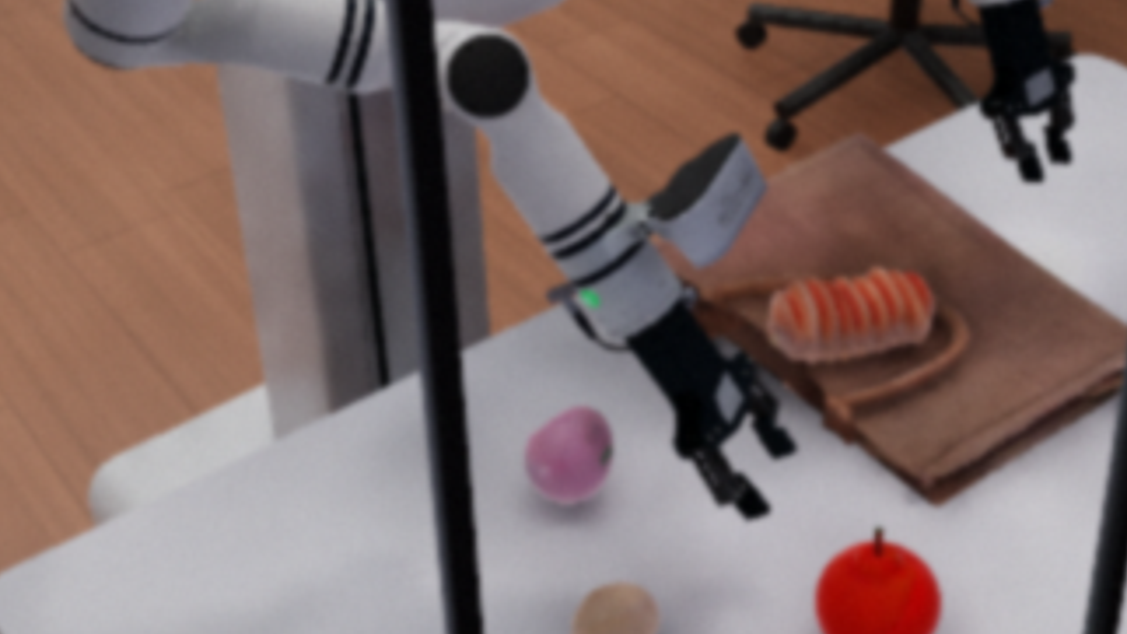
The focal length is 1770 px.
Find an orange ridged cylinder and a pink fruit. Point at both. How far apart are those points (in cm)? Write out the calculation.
Orange ridged cylinder: pixel (841, 327), depth ≈ 138.3 cm
Pink fruit: pixel (551, 453), depth ≈ 127.2 cm
Gap in the image plane ≈ 23.4 cm
Depth gap = 138.3 - 127.2 = 11.1 cm
Distance = √(gap in the image plane² + depth gap²) = √(23.4² + 11.1²) = 25.9 cm
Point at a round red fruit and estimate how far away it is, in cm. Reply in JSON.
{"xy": [866, 604], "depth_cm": 113.4}
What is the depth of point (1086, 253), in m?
1.562
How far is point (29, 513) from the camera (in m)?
2.346
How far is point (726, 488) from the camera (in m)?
1.109
